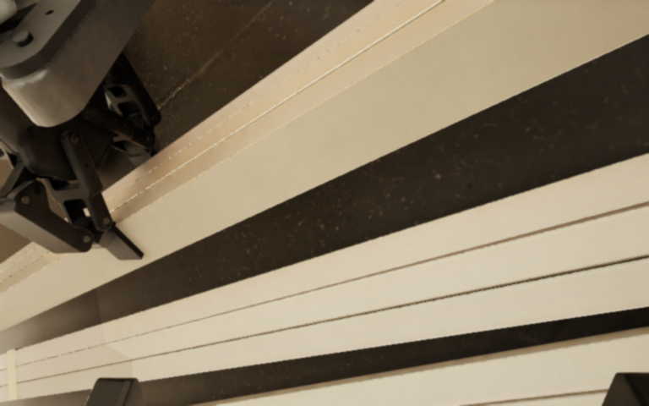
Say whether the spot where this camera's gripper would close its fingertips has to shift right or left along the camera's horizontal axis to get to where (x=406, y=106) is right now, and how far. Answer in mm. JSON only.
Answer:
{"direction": "right", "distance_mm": 25}

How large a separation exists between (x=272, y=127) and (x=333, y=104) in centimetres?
3.9

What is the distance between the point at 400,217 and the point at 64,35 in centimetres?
23.1

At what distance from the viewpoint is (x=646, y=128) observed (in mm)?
276

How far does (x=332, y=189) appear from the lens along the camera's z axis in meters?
0.416

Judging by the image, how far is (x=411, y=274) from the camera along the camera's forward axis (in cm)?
31.5

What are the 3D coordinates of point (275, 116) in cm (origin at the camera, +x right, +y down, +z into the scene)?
(-2.5, -4.3, 26.7)

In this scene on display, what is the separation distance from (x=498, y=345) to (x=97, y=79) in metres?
0.264

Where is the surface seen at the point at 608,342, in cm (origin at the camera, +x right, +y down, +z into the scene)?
(12.9, 6.3, 24.4)

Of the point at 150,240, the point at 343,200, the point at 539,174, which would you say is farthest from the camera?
the point at 343,200

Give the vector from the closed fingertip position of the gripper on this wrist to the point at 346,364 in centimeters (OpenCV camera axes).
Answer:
(0.6, 8.7, 28.5)

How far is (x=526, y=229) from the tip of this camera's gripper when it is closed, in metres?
0.184

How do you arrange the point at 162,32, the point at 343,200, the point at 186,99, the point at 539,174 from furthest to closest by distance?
1. the point at 162,32
2. the point at 186,99
3. the point at 343,200
4. the point at 539,174

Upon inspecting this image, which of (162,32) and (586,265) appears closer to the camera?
(586,265)

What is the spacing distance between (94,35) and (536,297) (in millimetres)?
247

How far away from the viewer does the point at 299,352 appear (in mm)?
371

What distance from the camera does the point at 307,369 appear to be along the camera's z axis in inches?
16.67

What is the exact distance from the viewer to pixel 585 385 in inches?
9.82

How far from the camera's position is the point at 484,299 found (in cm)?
28.4

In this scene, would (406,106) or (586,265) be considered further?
(586,265)

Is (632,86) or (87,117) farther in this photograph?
(87,117)

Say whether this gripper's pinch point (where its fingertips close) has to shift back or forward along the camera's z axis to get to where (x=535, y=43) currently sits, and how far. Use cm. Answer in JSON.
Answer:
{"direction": "forward", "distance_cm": 8.0}

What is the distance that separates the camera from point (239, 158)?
279 mm

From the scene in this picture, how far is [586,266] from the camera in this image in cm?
25.2

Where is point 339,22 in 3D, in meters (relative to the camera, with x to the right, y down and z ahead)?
(0.012, -0.141, 0.419)

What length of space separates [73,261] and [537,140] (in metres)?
0.347

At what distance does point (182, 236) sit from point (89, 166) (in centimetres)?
7.2
